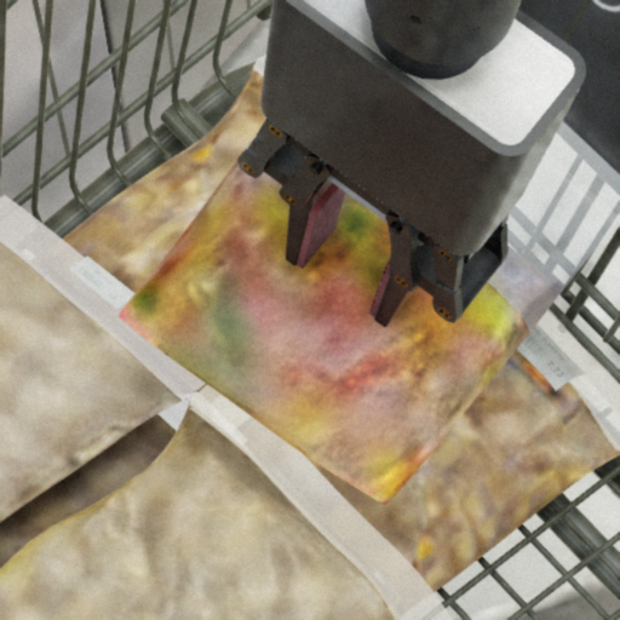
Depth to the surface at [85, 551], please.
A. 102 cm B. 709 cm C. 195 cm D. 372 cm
A. 102 cm
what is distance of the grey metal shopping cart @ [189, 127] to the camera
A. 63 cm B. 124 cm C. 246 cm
B. 124 cm
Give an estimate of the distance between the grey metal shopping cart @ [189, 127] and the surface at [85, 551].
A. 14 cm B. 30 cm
B. 30 cm
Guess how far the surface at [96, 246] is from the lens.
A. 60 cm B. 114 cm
B. 114 cm
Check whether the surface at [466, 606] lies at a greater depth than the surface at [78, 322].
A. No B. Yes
B. Yes
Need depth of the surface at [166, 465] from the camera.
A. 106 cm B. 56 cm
A. 106 cm
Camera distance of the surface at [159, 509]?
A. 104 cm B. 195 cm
A. 104 cm
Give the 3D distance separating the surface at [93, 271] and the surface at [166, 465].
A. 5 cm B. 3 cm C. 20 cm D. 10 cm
D. 10 cm
